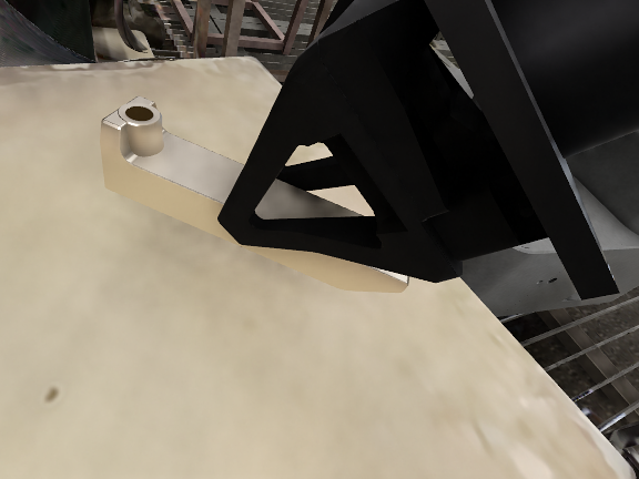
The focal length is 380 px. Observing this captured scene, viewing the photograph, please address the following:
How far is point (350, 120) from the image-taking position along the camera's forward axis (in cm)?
7.9

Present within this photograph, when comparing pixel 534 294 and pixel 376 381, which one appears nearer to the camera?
pixel 376 381

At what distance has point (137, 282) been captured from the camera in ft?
0.529

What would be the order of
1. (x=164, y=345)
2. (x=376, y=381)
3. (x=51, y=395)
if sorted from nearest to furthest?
(x=51, y=395) < (x=164, y=345) < (x=376, y=381)

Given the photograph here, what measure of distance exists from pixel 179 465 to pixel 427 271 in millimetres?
104

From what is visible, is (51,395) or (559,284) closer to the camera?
(51,395)

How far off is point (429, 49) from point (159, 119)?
9.9 centimetres

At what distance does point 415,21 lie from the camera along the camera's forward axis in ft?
0.294

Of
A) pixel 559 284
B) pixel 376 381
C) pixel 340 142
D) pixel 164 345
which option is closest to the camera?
pixel 340 142

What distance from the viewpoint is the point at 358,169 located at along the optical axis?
98mm

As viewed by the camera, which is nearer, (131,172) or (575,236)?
(575,236)

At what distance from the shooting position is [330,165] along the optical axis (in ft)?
0.487

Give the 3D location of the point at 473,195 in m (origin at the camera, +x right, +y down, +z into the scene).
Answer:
(0.033, -0.010, 0.087)

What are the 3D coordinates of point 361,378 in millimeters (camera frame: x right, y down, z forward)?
(18, 61, 169)

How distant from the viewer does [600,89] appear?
0.244ft

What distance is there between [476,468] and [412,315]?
0.069 meters

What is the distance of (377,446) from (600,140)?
0.417 feet

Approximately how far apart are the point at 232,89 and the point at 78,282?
19.3 centimetres

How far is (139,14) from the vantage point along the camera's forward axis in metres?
0.923

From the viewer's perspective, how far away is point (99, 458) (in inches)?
4.65

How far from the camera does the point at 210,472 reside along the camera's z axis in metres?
0.127

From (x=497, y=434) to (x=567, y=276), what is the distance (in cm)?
52.4

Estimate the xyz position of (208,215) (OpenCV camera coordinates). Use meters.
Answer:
(-0.043, -0.009, 0.143)
